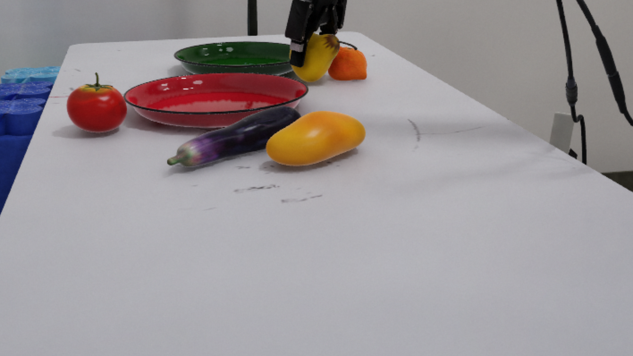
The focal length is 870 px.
Between the yellow pear located at (x=313, y=62) and the red fruit located at (x=105, y=113), the one lying at greater depth is the yellow pear.
Looking through the camera, the purple eggplant located at (x=206, y=152) is about 92.5 cm away.
The depth of the red plate located at (x=180, y=97) is 124.2 cm.
Looking through the camera, the point at (x=6, y=192) is about 147.0 cm away.
The yellow orange mango located at (x=297, y=139) lies at roughly 91.1 cm from the camera.
The estimated distance from the red fruit located at (x=105, y=113) to the point at (x=360, y=60) is 45.9 cm.
The estimated depth of the point at (x=46, y=343) from the camera is 56.5 cm.
